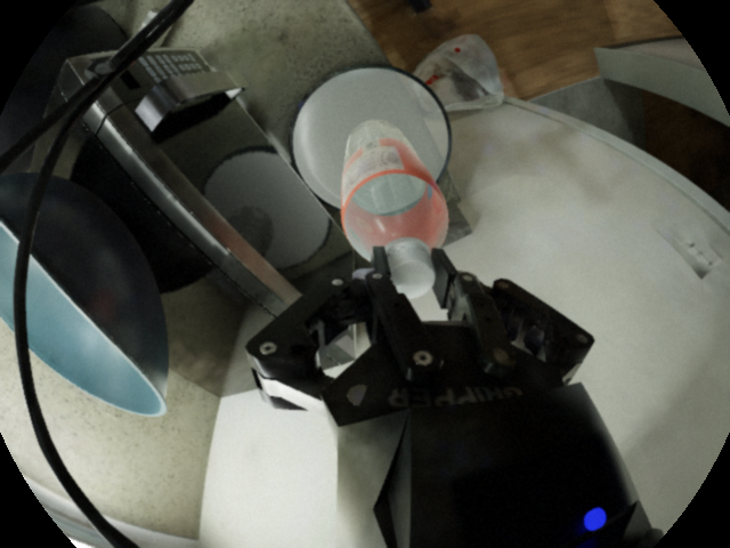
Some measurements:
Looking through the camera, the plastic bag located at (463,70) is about 78.2 centimeters away.
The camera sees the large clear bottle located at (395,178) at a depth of 17.6 centimeters.
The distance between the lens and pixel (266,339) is 8.4 centimeters.
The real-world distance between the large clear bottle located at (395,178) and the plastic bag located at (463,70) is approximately 98.8 centimeters.
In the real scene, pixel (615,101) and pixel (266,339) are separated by 204.8 centimeters, point to point.
